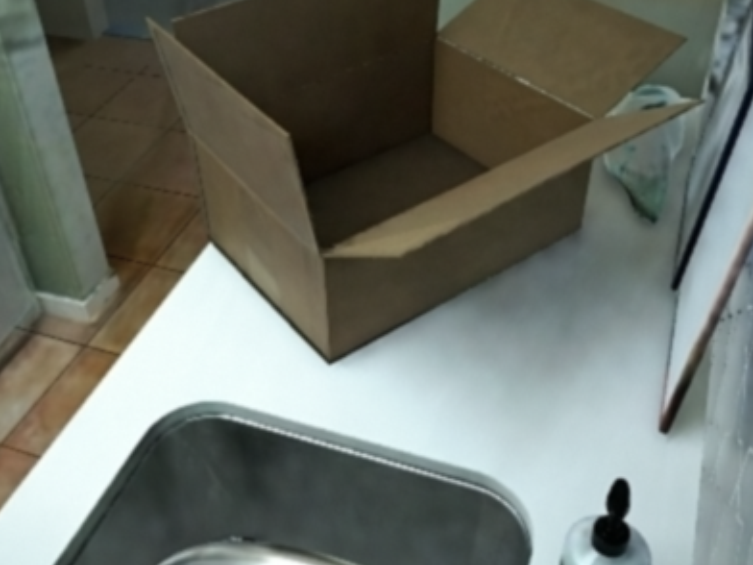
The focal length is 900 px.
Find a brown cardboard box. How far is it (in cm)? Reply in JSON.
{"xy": [417, 145], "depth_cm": 137.0}
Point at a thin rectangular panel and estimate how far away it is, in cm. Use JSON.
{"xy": [727, 116], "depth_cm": 101.6}
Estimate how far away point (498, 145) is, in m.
1.267
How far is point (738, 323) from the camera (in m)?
0.805
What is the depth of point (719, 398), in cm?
84.2
